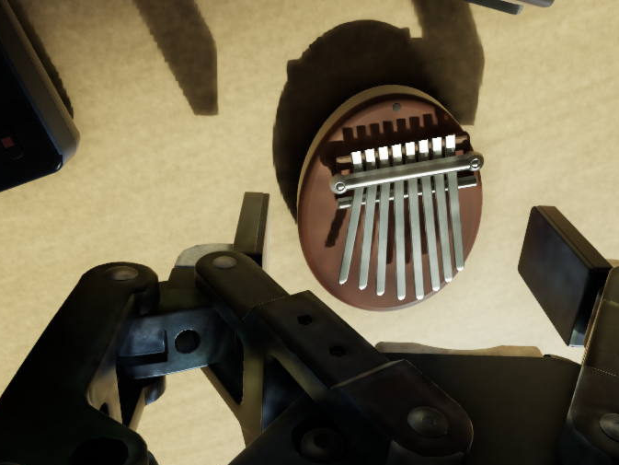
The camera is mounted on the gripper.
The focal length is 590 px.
<question>the camera and the point at column 118, row 210 less than 43 centimetres apart? Write 1 for yes and 0 for no.</question>
<answer>1</answer>
<question>For this image, determine the depth of the point at column 195, row 186. Measure in cm. No need to be exact. Say it as you would aloud.</question>
<answer>nineteen centimetres</answer>
<question>Farther one, the point at column 144, row 401 or the point at column 137, row 93?</question>
<answer>the point at column 137, row 93</answer>
<question>Is the point at column 17, row 87 farther from the camera than the point at column 539, row 179, or is it the other way around?</question>
<answer>the point at column 539, row 179</answer>
<question>Give me the range from the camera to the point at column 55, row 125. Measure in cm. No need to be exact. Say it as you would aloud.</question>
<answer>sixteen centimetres</answer>
